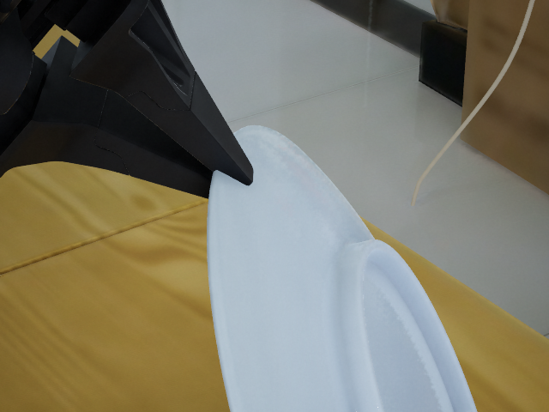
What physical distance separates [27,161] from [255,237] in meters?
0.070

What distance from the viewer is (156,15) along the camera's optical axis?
43.6 centimetres

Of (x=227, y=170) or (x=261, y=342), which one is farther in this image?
(x=227, y=170)

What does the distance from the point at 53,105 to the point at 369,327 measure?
12.5 centimetres

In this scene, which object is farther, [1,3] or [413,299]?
[413,299]

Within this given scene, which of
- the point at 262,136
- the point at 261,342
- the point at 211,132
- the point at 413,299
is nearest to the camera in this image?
the point at 261,342

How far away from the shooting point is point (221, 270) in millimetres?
402

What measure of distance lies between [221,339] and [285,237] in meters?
0.058

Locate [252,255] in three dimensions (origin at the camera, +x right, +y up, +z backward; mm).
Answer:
(-6, -14, -416)

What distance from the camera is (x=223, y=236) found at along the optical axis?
1.352ft

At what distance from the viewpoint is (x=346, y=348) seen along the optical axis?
427mm

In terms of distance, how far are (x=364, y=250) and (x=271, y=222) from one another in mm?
43

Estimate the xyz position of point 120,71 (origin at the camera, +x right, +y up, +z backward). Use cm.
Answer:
(-4.4, 3.8, -40.5)

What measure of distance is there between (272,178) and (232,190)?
2.9 cm

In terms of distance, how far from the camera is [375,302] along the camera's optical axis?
477mm

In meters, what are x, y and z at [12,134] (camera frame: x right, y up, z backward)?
(-0.076, 0.021, -0.413)

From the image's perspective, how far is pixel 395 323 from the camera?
491 millimetres

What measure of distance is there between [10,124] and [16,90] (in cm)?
6.7

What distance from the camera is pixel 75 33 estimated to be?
40.4cm

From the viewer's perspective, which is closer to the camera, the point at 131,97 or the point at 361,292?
the point at 131,97

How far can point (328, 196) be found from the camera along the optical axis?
49.4cm

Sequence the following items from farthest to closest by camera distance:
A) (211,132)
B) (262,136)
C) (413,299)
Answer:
1. (413,299)
2. (262,136)
3. (211,132)

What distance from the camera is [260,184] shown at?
1.466 ft
